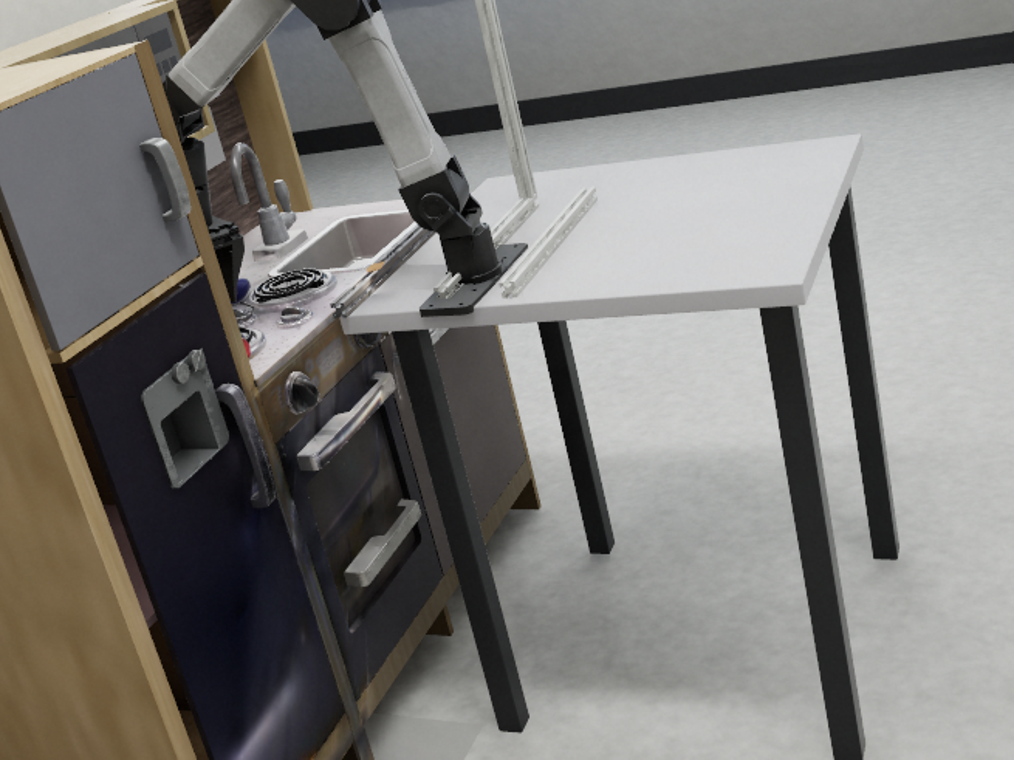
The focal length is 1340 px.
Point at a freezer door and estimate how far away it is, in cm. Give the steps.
Pixel: (59, 167)
Edges: (50, 90), (131, 299)
Size in pixels = sqrt((131 - 50)**2 + (299 - 90)**2) = 224 px
True size ~ 23.8 cm
Distance = focal length * true size / size in pixels = 1340 * 23.8 / 224 = 142.4 cm
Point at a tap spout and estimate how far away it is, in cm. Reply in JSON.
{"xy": [237, 155], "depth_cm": 202.5}
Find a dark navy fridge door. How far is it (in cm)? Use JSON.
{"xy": [231, 573], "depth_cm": 158.0}
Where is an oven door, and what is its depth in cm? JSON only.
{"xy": [359, 454], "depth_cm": 187.6}
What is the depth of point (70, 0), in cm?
208.1
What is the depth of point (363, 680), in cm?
182.8
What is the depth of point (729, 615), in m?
1.967
